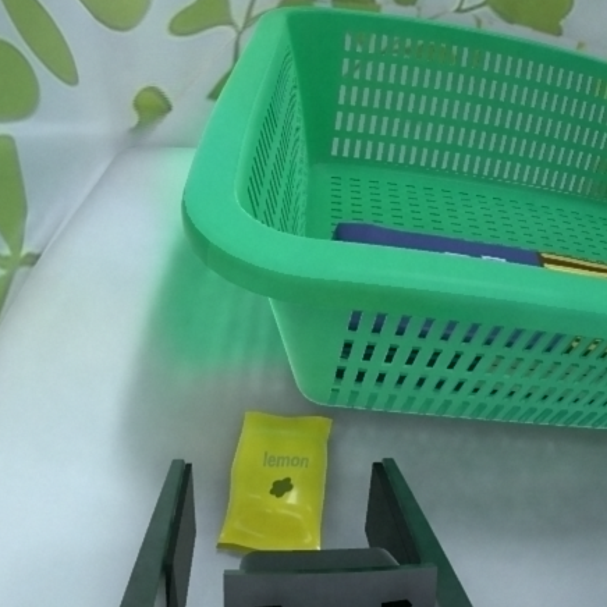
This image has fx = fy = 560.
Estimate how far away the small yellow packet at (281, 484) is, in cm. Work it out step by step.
Physical size ≈ 3.4 cm
Edge pixels: (231, 480), (324, 489)
Size in the image = sqrt((324 - 231)^2 + (489 - 480)^2) = 93 px
Depth = focal length * physical size / size in the image = 560 * 3.4 / 93 = 20.5 cm
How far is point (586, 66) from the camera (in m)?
0.28
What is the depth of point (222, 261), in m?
0.14
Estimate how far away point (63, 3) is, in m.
0.26
